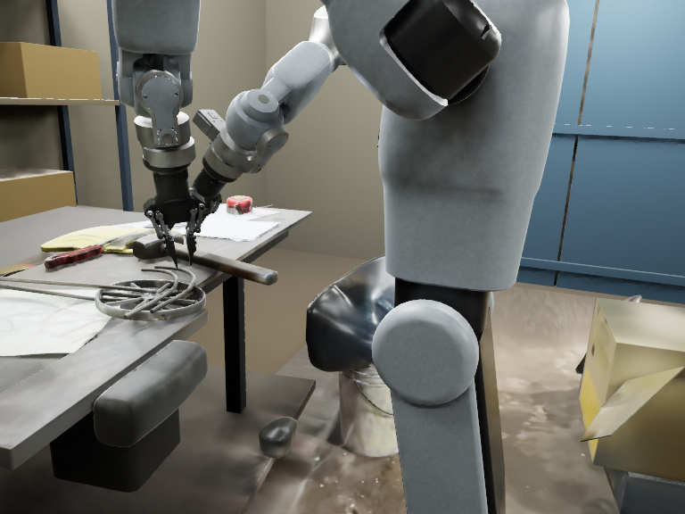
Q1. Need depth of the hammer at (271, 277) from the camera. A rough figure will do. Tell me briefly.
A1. 95 cm, roughly.

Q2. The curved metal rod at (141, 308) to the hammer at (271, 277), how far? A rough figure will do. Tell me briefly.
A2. Somewhere around 25 cm.

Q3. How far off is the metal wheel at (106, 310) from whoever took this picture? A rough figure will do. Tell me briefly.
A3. Around 76 cm.

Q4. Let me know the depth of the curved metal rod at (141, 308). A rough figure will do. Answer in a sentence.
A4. I'd say 75 cm.

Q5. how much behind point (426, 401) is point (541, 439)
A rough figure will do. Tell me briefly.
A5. by 136 cm

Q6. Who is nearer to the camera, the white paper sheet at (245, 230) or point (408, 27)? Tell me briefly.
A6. Going with point (408, 27).

